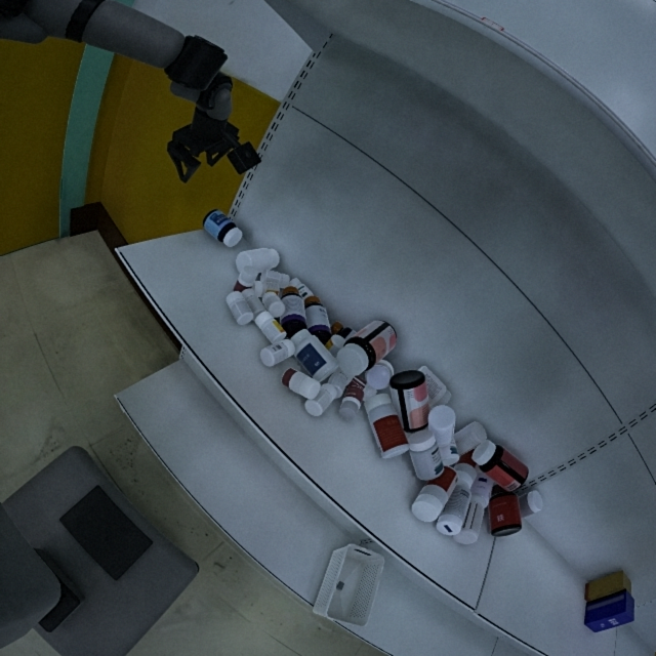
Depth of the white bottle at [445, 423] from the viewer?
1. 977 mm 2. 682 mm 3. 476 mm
3.
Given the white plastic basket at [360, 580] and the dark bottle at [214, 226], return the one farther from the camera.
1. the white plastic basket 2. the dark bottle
1.
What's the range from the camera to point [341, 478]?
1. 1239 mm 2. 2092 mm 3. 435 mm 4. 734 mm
3.
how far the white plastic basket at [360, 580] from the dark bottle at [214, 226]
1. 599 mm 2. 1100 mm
2.
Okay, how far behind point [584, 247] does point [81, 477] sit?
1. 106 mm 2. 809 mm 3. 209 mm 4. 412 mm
3.
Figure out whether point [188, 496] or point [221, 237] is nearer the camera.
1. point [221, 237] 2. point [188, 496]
1.
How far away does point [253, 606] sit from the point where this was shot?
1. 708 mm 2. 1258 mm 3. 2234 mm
1.
